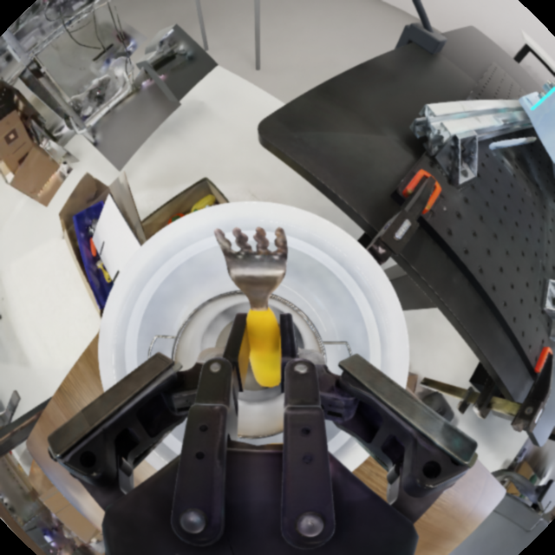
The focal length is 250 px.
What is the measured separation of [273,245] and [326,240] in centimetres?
4.1

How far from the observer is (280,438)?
7.07 inches

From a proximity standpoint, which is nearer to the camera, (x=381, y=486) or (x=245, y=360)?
(x=245, y=360)

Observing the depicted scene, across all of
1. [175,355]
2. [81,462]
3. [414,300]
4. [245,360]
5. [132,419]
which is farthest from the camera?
[414,300]

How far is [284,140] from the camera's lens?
21.2 cm

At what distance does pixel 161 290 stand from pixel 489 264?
0.296 m

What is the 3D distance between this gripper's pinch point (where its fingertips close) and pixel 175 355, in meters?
0.060

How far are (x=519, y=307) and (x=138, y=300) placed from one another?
0.358 m

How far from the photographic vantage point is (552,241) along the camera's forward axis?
0.658ft

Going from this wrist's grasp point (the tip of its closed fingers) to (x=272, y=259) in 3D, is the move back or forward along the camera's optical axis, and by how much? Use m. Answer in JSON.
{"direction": "back", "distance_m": 0.033}

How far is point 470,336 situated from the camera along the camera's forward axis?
0.190 metres

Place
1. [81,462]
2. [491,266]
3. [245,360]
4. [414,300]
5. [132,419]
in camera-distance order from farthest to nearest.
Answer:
1. [414,300]
2. [491,266]
3. [245,360]
4. [132,419]
5. [81,462]

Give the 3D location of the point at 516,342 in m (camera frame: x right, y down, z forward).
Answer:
(0.261, 0.072, 0.182)

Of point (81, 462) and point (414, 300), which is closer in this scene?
point (81, 462)

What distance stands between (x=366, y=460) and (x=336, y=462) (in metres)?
0.208

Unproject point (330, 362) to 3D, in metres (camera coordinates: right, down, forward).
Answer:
(0.045, 0.071, 0.201)

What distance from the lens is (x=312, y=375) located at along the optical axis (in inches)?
3.39

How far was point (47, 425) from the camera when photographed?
0.601ft

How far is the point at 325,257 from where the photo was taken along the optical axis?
0.554ft

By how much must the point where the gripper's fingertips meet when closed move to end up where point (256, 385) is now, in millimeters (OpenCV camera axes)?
(-11, 66, 69)

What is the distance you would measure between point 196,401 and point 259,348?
0.191 ft

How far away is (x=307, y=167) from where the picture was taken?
0.208 metres

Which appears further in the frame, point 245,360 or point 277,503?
point 245,360

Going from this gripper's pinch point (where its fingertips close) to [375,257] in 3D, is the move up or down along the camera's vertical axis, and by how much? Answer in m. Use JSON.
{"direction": "up", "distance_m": 0.041}

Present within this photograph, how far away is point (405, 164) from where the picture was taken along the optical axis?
0.214 m

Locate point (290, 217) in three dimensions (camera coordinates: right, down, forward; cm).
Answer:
(0.8, -3.9, 15.9)

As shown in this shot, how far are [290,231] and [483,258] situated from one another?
19.4 cm
